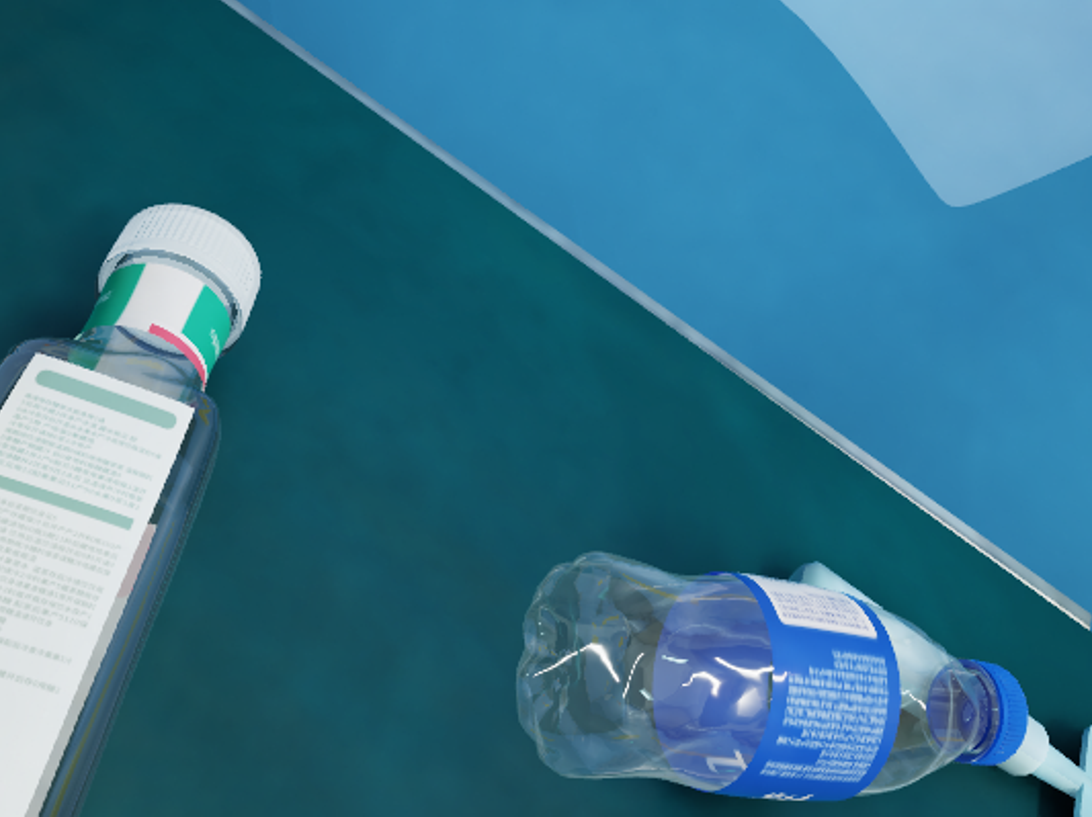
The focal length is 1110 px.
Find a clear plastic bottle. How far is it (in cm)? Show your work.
Pixel: (640, 695)
Edges: (746, 796), (771, 577)
Apparent size = sqrt((771 - 746)**2 + (796 - 577)**2) = 220 px
Real size ~ 5.8 cm
Depth = focal length * real size / apparent size = 1110 * 5.8 / 220 = 29.3 cm
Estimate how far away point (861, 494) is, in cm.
43.9
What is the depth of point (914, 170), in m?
0.439
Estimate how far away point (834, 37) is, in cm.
42.4
